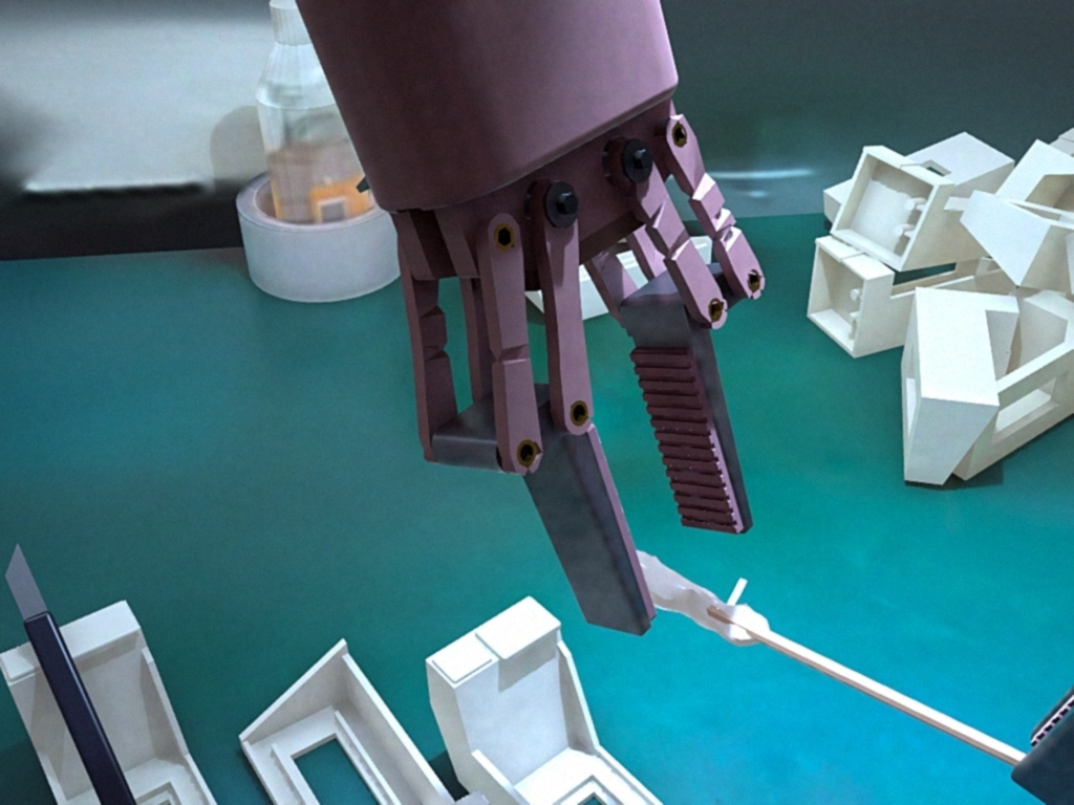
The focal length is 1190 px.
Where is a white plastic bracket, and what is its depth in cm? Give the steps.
Position in the image: (876, 201)
Opposite edges: (891, 267), (941, 176)
Size in the image = sqrt((941 - 891)**2 + (267 - 176)**2) = 104 px
Actual size ~ 5.2 cm
Distance from the camera = focal length * actual size / size in the image = 1190 * 5.2 / 104 = 59.5 cm
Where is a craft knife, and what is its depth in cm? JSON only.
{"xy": [20, 578], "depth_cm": 41.7}
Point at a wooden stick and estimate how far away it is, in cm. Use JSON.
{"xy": [734, 618], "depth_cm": 35.1}
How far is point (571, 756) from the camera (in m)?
0.436
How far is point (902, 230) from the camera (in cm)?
61.9
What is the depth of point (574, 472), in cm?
27.9
